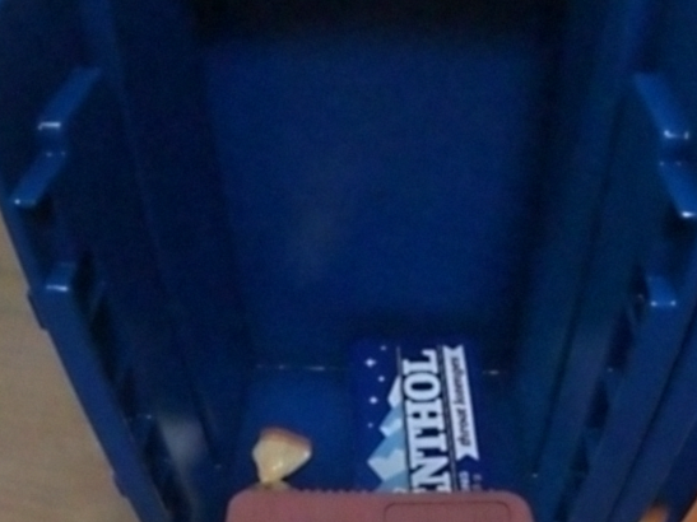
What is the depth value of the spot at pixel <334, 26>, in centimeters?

About 15.6 centimeters.

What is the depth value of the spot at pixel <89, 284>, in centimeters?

About 11.8 centimeters.

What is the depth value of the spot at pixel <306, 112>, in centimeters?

About 17.1 centimeters.

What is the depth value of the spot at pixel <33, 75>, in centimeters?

About 9.8 centimeters.

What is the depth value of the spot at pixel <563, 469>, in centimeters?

About 15.0 centimeters.

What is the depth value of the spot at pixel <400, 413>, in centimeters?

About 19.0 centimeters.

